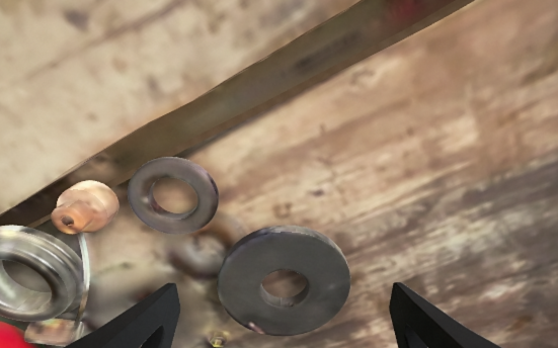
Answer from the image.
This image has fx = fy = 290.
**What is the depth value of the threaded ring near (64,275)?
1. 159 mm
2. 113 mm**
2

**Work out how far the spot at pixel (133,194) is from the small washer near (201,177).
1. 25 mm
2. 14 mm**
1

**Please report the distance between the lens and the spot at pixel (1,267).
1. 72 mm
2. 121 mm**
2

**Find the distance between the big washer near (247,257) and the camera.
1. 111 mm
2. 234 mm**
1

